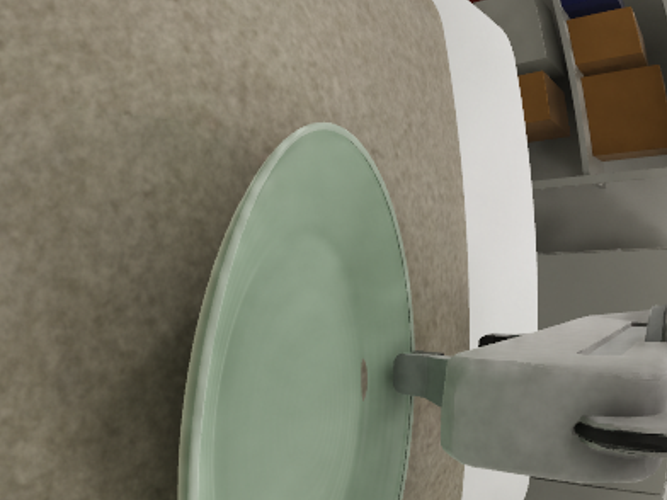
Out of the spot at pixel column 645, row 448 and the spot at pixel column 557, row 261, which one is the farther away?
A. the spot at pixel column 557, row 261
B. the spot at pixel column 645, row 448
A
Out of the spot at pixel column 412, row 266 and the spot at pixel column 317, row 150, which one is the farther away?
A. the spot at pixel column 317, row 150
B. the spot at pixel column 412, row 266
B
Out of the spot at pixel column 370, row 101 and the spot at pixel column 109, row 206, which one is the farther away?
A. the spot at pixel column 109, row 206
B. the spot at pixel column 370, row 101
B
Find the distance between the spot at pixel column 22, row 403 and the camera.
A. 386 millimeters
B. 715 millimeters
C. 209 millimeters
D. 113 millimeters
D
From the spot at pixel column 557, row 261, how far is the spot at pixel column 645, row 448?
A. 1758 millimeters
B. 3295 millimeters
A
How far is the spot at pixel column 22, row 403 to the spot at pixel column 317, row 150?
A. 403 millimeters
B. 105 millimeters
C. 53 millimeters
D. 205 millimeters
B
